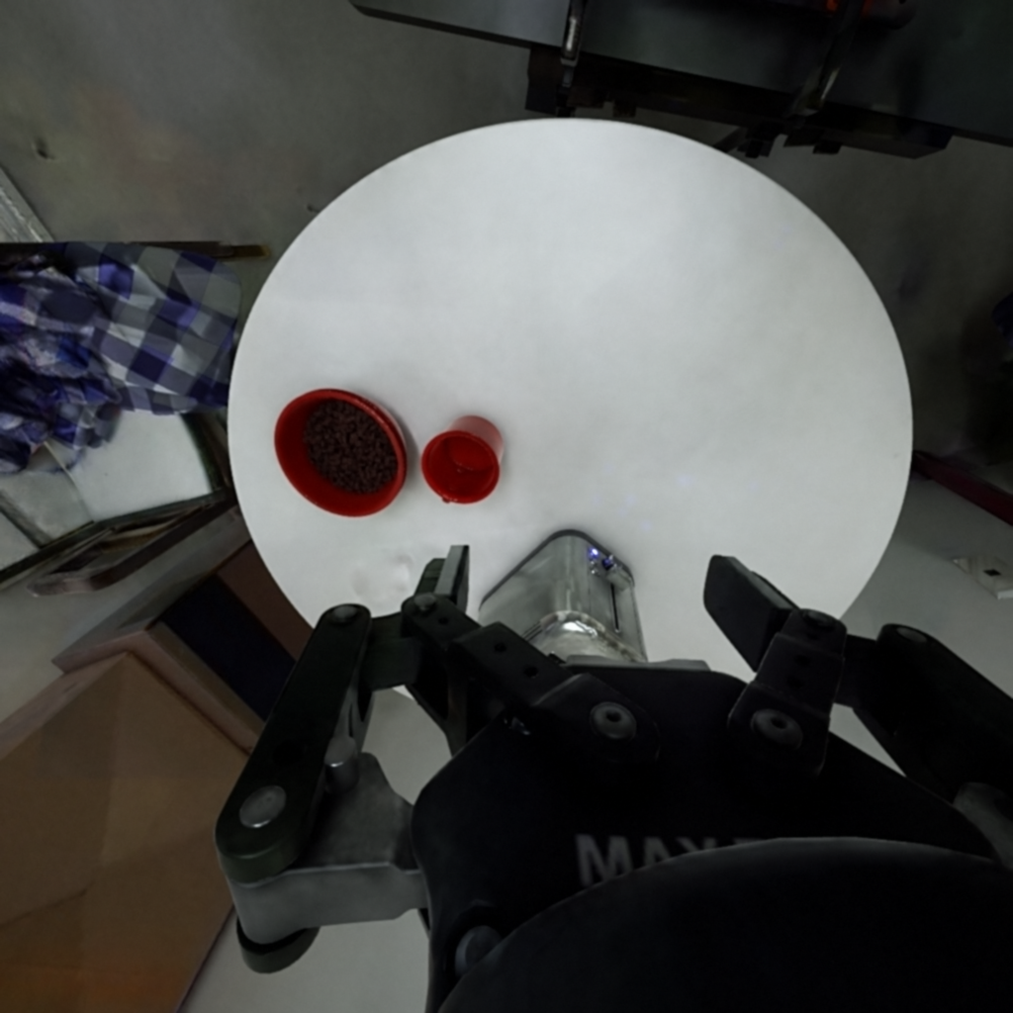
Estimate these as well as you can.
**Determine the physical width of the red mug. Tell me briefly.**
The width of the red mug is 0.111 m.

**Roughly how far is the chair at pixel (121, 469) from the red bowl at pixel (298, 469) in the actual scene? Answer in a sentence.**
The red bowl at pixel (298, 469) lies at a distance from the chair at pixel (121, 469) of about 0.629 m.

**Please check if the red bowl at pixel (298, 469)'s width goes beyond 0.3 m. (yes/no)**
no

